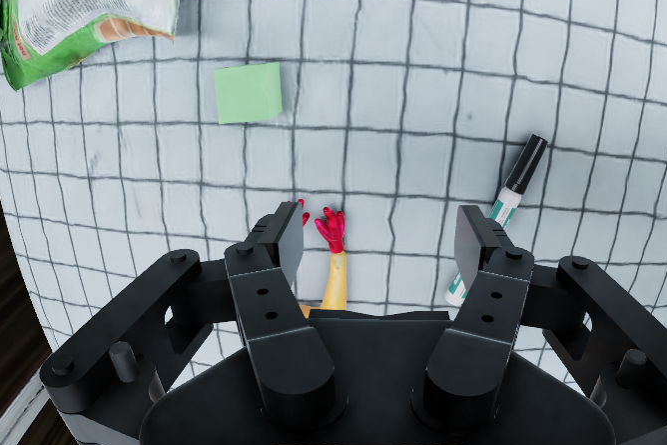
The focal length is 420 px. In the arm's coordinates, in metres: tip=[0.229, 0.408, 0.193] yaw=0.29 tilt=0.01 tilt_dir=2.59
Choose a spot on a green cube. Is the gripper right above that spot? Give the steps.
Green cube: pixel (240, 85)
Going straight down, the gripper lands at: (380, 141)
Offset right in the image ≈ -0.088 m
Offset up in the image ≈ 0.044 m
Image right, in the arm's axes = (cos(yaw), sin(yaw)) = (cos(0.29), sin(0.29)) = (0.958, 0.286)
Image up, in the arm's axes = (-sin(yaw), cos(yaw)) = (-0.286, 0.958)
Move = offset right × image right + offset up × image up = -0.088 × (0.958, 0.286) + 0.044 × (-0.286, 0.958) = (-0.097, 0.017) m
Goal = tip + move = (0.229, 0.408) + (-0.097, 0.017) = (0.132, 0.425) m
Length of the move = √((-0.097)² + 0.017²) = 0.098 m
Lined up (within 0.02 m)? 0.098 ≥ 0.02, so no
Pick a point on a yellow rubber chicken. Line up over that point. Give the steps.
Yellow rubber chicken: pixel (333, 225)
Going straight down, the gripper lands at: (380, 141)
Offset right in the image ≈ -0.033 m
Offset up in the image ≈ -0.061 m
Image right, in the arm's axes = (cos(yaw), sin(yaw)) = (cos(0.29), sin(0.29)) = (0.958, 0.286)
Image up, in the arm's axes = (-sin(yaw), cos(yaw)) = (-0.286, 0.958)
Move = offset right × image right + offset up × image up = -0.033 × (0.958, 0.286) + (-0.061) × (-0.286, 0.958) = (-0.014, -0.068) m
Goal = tip + move = (0.229, 0.408) + (-0.014, -0.068) = (0.215, 0.340) m
Length of the move = √((-0.014)² + (-0.068)²) = 0.069 m
Lined up before moving (within 0.02 m)? 0.069 ≥ 0.02, so no
